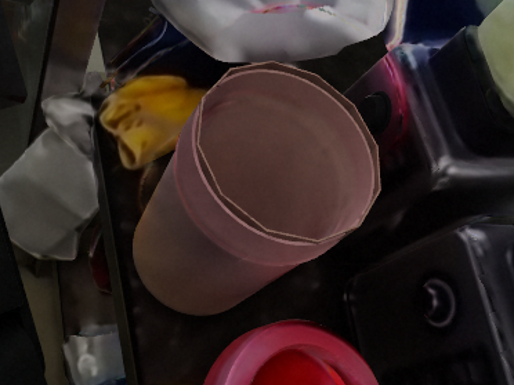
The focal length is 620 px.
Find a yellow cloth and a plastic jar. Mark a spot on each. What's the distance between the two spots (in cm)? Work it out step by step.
Yellow cloth: pixel (141, 133), depth ≈ 68.1 cm
Plastic jar: pixel (294, 193), depth ≈ 60.1 cm
Offset across the image ≈ 17.5 cm
Depth offset = 68.1 - 60.1 = 8.0 cm
Total distance = √(offset across the image² + depth offset²) = √(17.5² + 8.0²) = 19.2 cm
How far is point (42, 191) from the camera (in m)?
0.794
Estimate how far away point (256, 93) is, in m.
0.523
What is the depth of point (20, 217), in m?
0.855
